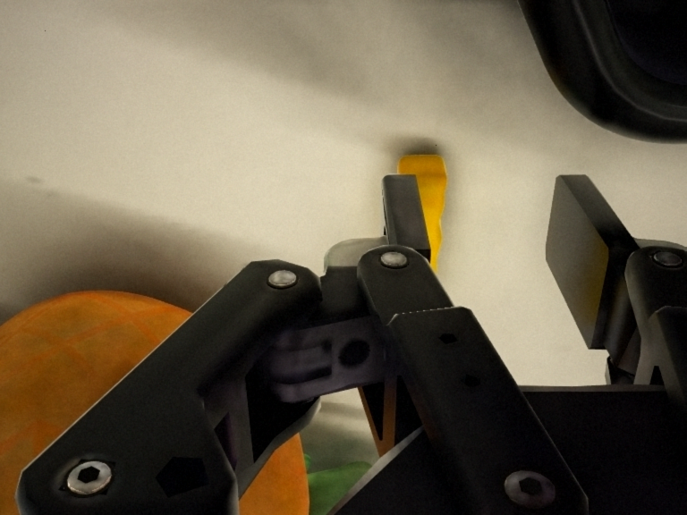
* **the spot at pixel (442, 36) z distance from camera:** 17.4 centimeters
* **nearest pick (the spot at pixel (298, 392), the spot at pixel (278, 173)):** the spot at pixel (298, 392)
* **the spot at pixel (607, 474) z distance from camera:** 9.1 centimeters
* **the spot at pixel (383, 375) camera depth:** 13.4 centimeters
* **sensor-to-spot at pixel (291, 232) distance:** 21.2 centimeters
